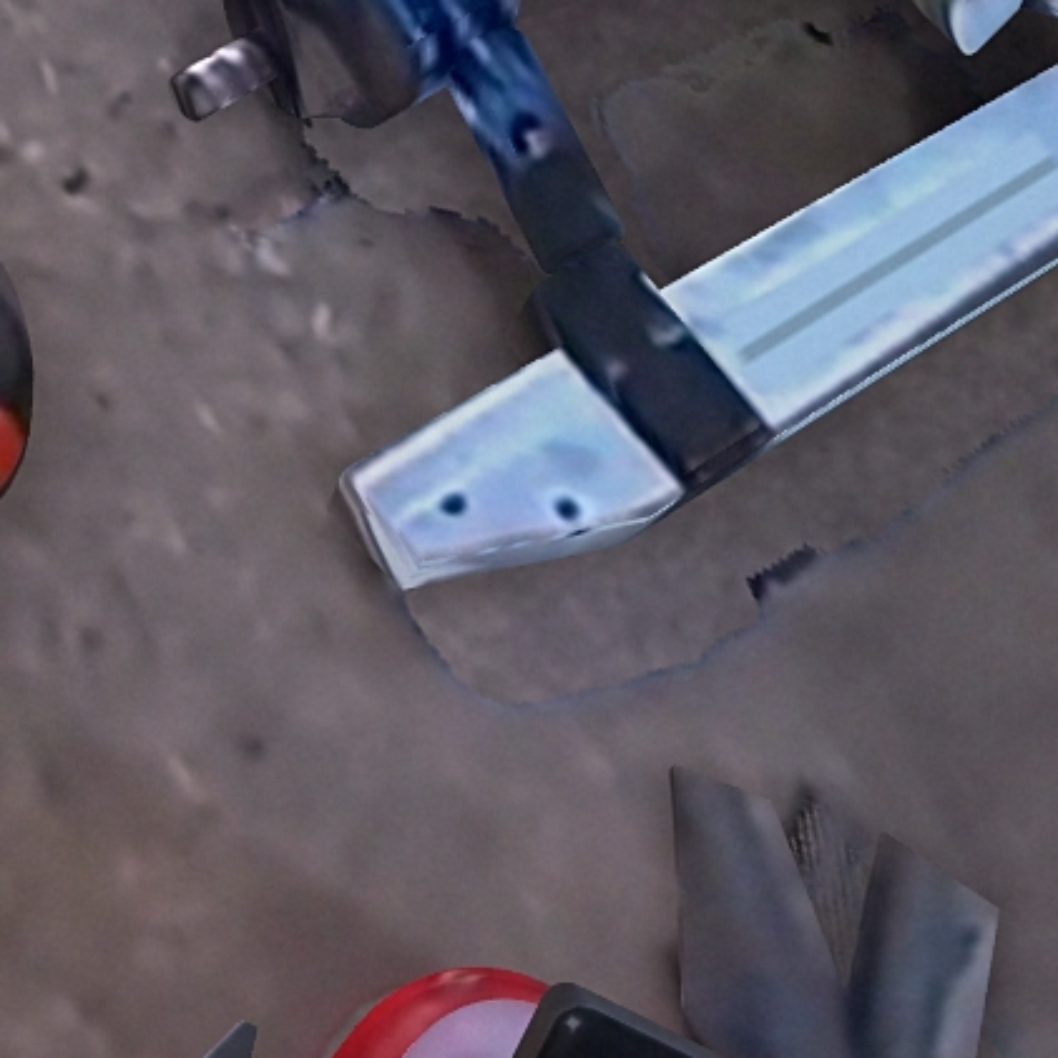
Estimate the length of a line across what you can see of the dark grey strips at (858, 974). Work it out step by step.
Physical size ~ 8.8 cm
Edges: (679, 946), (984, 995)
Size in pixels = sqrt((984 - 679)**2 + (995 - 946)**2) = 309 px
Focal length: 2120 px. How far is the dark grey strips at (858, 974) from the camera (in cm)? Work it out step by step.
Distance from the camera = focal length * physical size / size in pixels = 2120 * 8.8 / 309 = 60.4 cm
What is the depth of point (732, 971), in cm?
56.1
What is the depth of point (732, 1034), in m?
0.555
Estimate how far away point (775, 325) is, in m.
0.598
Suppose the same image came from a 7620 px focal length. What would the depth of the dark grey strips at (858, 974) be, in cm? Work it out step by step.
Distance from the camera = focal length * physical size / size in pixels = 7620 * 8.8 / 309 = 217.0 cm
